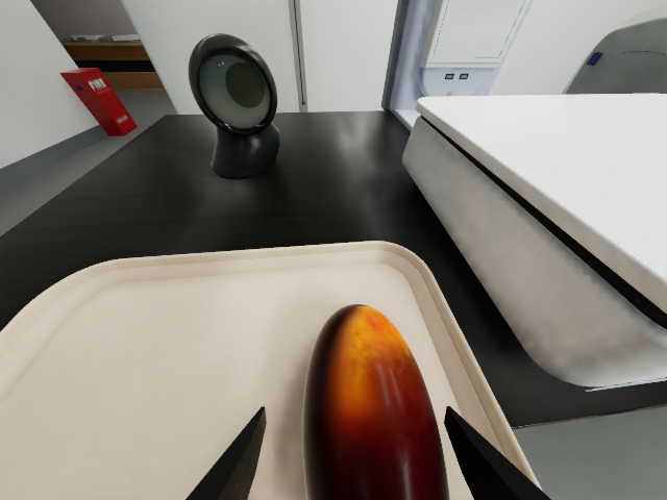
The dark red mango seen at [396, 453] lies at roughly 0.07 m from the camera.
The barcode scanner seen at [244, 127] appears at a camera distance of 0.27 m.
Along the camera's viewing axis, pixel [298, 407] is 0.13 m out.
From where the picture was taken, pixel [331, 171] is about 0.33 m away.
